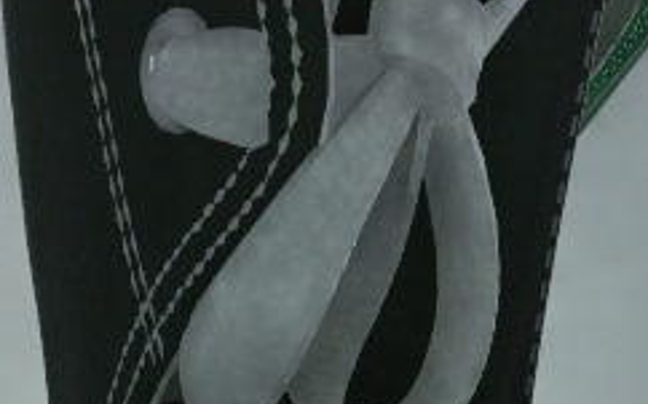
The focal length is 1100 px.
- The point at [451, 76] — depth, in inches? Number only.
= 3.2
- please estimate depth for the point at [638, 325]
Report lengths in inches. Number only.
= 14.2
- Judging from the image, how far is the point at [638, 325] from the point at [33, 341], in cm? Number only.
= 19.9
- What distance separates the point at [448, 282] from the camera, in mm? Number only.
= 100
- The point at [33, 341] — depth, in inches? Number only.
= 14.0
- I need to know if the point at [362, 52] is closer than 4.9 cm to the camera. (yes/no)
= no
